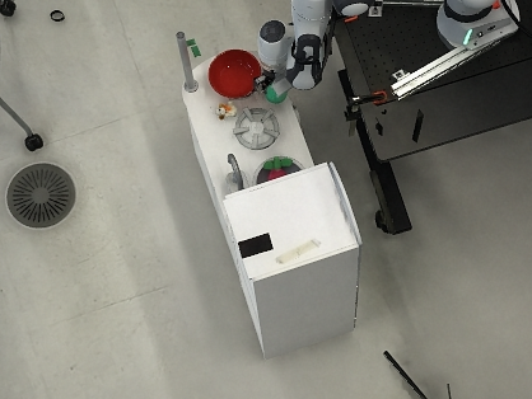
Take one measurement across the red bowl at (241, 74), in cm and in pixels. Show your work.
Actual size ≈ 14.9 cm
Opposite edges: (222, 95), (245, 51)
Size in pixels = √((245 − 222)² + (95 − 51)²) = 50 px
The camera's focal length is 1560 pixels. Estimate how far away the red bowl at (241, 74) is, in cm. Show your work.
Depth = focal length × actual size / size in pixels = 1560 × 14.9 / 50 = 464.9 cm
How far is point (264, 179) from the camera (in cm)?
464.9
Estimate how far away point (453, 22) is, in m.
4.218
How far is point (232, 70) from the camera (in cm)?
468.9
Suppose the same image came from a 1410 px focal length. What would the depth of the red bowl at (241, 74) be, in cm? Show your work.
Depth = focal length × actual size / size in pixels = 1410 × 14.9 / 50 = 420.2 cm
